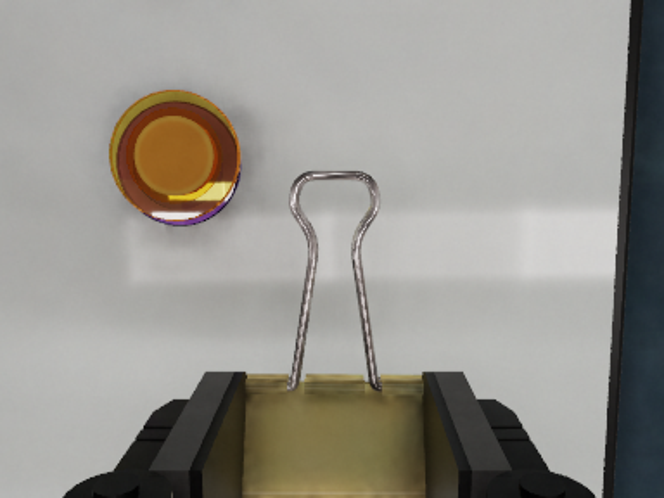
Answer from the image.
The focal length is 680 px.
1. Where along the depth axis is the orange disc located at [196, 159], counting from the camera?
156mm.
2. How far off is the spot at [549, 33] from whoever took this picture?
163mm.
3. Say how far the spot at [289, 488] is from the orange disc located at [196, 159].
78mm.
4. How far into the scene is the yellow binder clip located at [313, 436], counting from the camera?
117mm.
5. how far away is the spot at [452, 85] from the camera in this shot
166mm.
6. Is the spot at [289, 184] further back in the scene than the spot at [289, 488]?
Yes.
